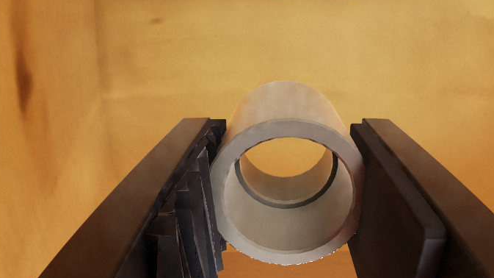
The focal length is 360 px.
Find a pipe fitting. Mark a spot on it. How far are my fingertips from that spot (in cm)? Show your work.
Where the fingertips would meet: at (286, 176), depth ~ 8.4 cm
Pipe fitting: at (286, 223), depth ~ 8.4 cm
Ahead = object depth - fingertip depth = 8.4 - 8.4 = 0.0 cm
Right of the fingertips ~ 0.0 cm
Down from the fingertips ~ 1.1 cm
Total distance = sqrt(ahead**2 + right**2 + down**2) = sqrt(0.0**2 + 0.0**2 + 1.1**2) = 1.1 cm
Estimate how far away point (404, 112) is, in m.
0.21
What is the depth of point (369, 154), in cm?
6.3
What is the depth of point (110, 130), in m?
0.21
